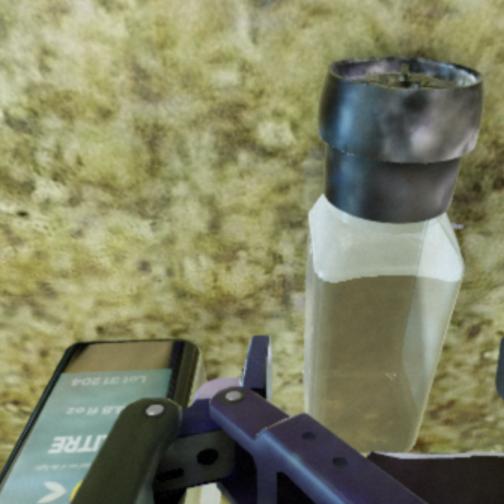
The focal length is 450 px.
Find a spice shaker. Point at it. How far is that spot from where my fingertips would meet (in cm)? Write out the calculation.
Where the fingertips would meet: at (380, 348), depth ≈ 17.0 cm
Spice shaker: at (373, 273), depth ≈ 15.3 cm
Ahead = object depth - fingertip depth = 15.3 - 17.0 = -1.7 cm
Right of the fingertips ≈ -0.5 cm
Down from the fingertips ≈ -2.9 cm
Total distance = √(ahead² + right² + down²) = √((-1.7)² + (-0.5)² + (-2.9)²) = 3.4 cm
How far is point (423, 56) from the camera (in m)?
0.16
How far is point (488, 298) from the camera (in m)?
0.23
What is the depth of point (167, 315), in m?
0.23
